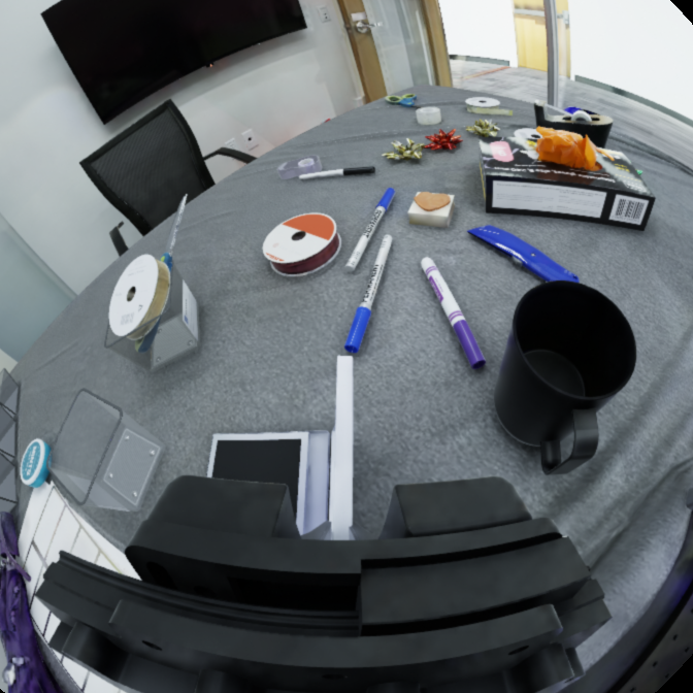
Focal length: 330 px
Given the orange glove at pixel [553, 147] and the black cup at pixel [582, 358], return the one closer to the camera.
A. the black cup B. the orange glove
A
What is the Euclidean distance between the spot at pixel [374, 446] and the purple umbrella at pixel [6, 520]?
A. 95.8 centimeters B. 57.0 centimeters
B
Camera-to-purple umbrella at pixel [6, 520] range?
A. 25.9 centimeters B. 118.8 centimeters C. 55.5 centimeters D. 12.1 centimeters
A
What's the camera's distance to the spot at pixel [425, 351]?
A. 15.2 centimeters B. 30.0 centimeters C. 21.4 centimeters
B
